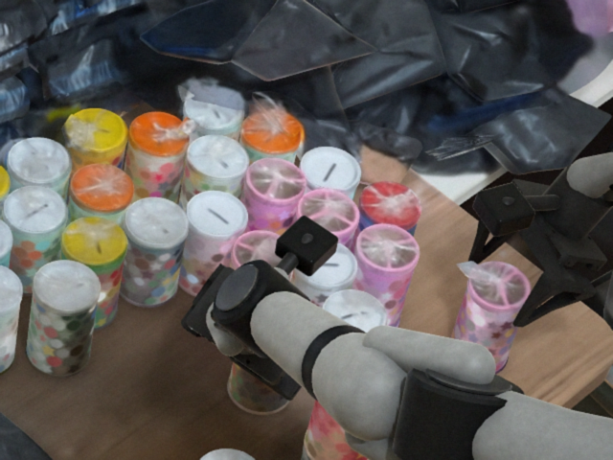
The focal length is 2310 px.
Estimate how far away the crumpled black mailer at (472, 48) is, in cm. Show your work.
Physical size ≈ 11.8 cm
Opposite edges: (440, 22), (526, 92)
Size in the image = √((526 - 440)² + (92 - 22)²) = 111 px
Depth = focal length · physical size / size in the image = 2310 · 11.8 / 111 = 245.6 cm
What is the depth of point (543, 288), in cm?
214.0
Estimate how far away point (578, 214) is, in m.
2.137
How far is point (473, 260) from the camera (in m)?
2.233
